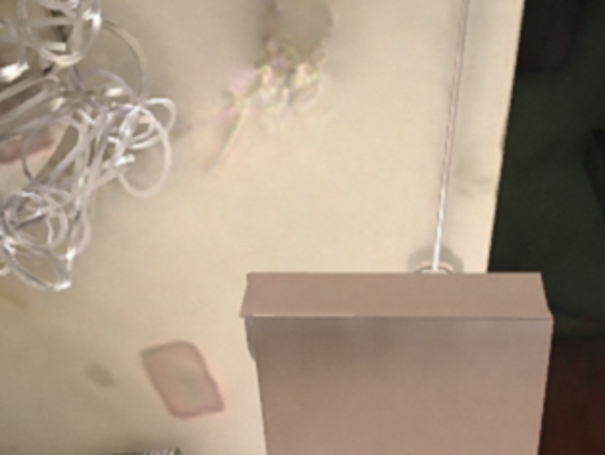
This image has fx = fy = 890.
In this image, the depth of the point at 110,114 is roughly 257 millimeters.
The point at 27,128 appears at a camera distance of 265 millimeters.
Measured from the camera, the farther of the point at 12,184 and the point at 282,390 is the point at 12,184.
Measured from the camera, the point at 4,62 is 260 millimeters away.
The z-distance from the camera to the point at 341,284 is 154 millimeters.
